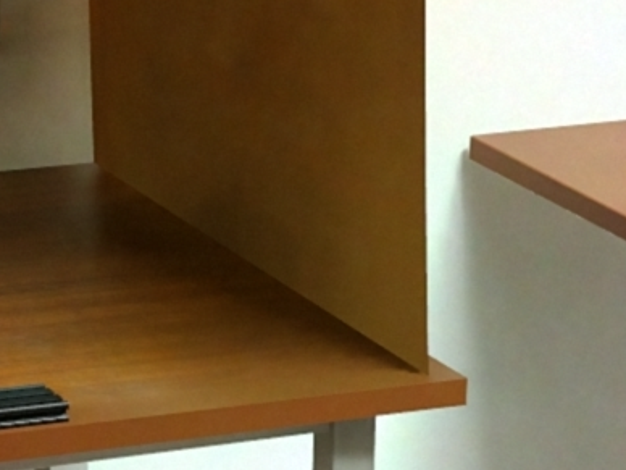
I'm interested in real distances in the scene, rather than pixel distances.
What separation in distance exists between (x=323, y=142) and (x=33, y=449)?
0.49 m

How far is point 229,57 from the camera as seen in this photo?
4.78 meters

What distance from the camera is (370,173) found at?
14.826 ft

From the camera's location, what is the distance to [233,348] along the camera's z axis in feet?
14.87

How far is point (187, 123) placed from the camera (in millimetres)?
4898

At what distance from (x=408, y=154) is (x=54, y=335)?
38.5 cm

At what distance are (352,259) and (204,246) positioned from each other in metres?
0.31

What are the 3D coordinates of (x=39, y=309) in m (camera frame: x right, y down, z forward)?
(-0.258, 0.070, 4.634)

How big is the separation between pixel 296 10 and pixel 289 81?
0.07 m

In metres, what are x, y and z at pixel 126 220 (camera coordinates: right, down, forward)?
(-0.187, -0.015, 4.938)

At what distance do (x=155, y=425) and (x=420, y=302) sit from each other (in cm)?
28.7

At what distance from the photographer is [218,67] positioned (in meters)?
4.81

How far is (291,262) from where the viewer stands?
185.57 inches

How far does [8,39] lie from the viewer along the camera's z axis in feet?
16.64

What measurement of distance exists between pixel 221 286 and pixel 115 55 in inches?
16.51

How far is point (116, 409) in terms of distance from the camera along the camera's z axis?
171.16 inches

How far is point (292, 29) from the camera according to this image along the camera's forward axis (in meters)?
4.63

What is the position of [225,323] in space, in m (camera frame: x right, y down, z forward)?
(-0.082, 0.083, 4.606)
